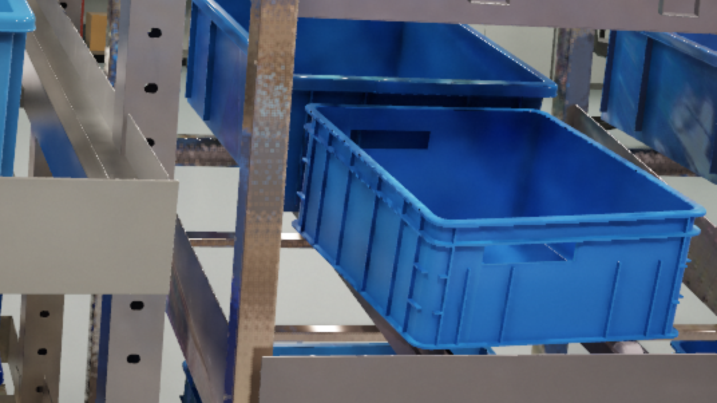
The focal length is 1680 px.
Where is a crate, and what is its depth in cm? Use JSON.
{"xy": [591, 271], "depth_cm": 168.8}
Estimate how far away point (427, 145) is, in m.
2.01
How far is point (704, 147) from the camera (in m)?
2.28
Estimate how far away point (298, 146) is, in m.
1.97
